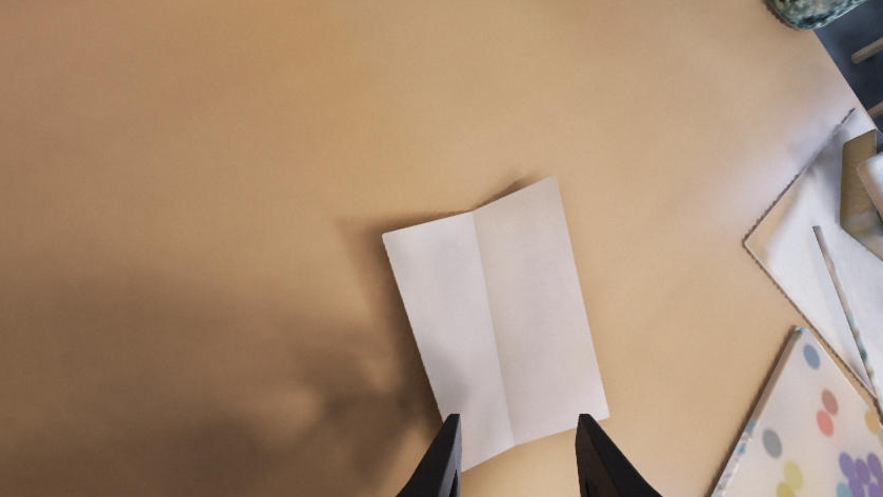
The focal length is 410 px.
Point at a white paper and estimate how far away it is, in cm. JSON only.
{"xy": [507, 278], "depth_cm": 16.2}
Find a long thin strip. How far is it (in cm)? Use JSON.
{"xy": [819, 236], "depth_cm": 26.4}
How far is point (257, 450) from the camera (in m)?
0.122
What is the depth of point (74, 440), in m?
0.106
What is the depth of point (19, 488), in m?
0.100
